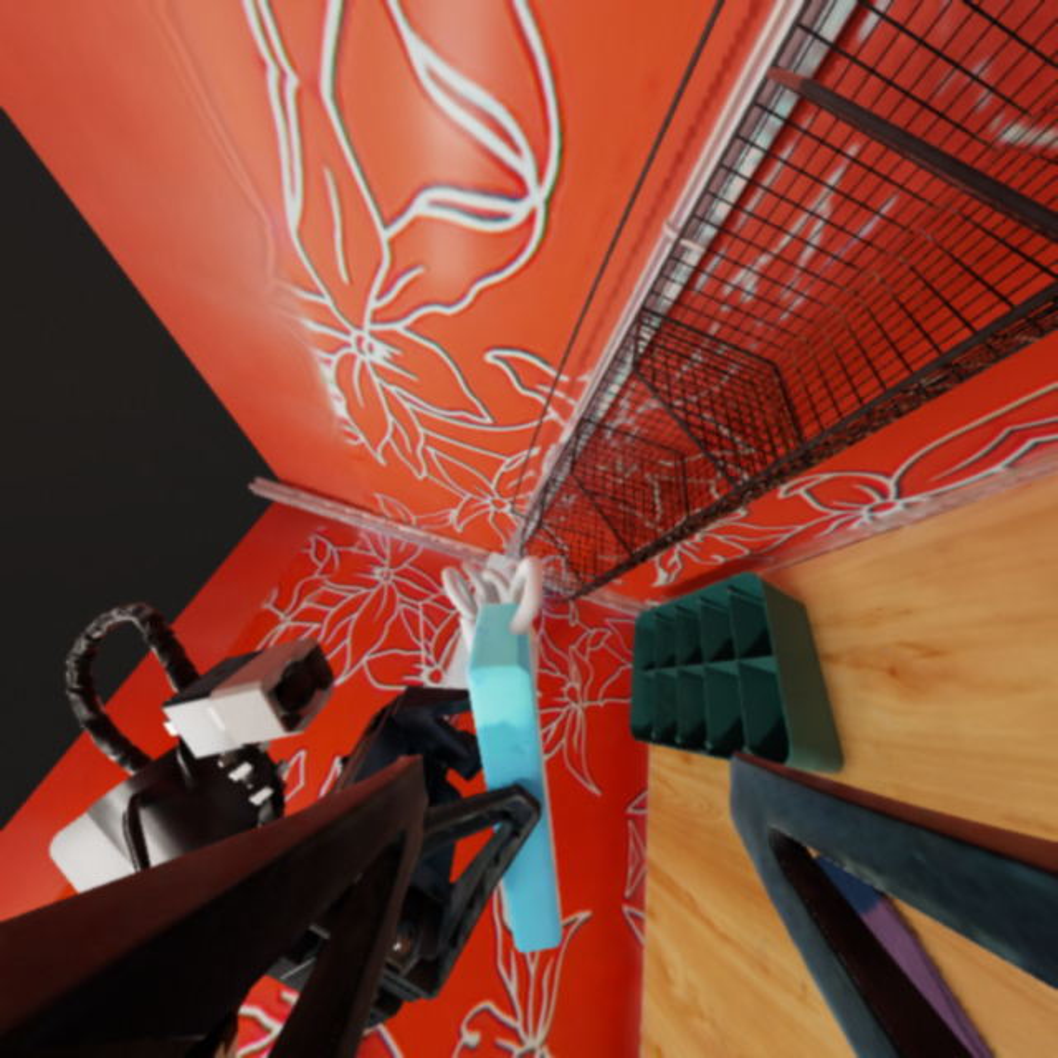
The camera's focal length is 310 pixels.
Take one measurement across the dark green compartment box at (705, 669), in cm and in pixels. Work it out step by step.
Real span: about 30.3 cm
Edges: (633, 666), (823, 675)
Span in pixels = sqrt((823 - 633)^2 + (675 - 666)^2) = 190 px
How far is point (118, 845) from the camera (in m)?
0.15
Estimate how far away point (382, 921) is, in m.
0.05
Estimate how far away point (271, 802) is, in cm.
14.7
